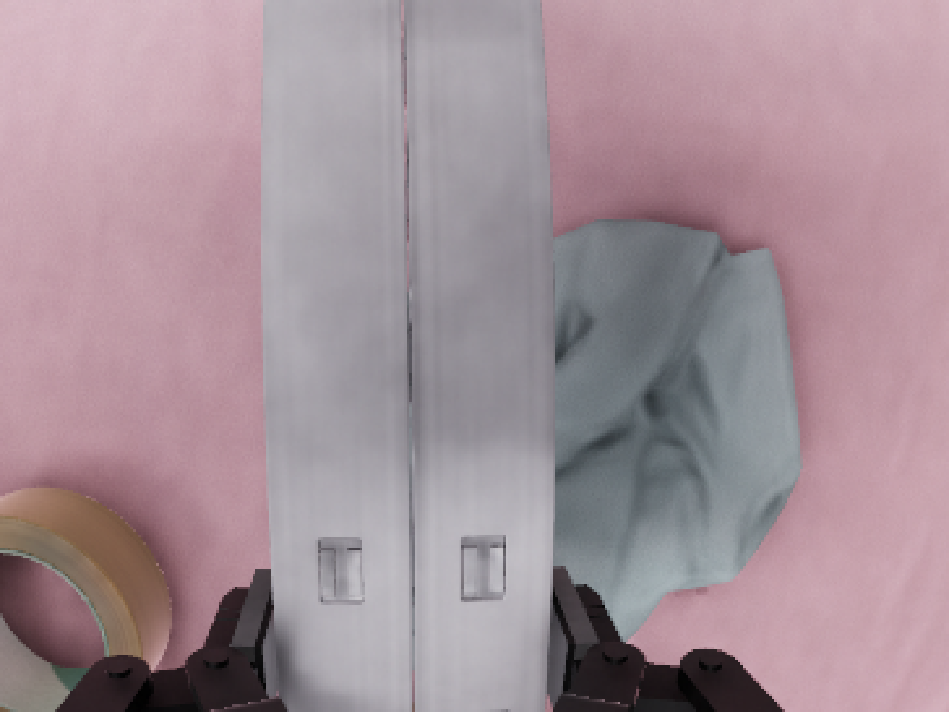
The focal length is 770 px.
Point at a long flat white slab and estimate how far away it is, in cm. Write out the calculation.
Location: (319, 136)
Opposite edges: (261, 271), (555, 271)
Apparent size = 555 - 261 = 294 px
True size ~ 6.1 cm
Depth = focal length * true size / apparent size = 770 * 6.1 / 294 = 16.0 cm
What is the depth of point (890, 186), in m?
0.319
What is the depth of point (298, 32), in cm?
15.9
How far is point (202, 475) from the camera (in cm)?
31.7
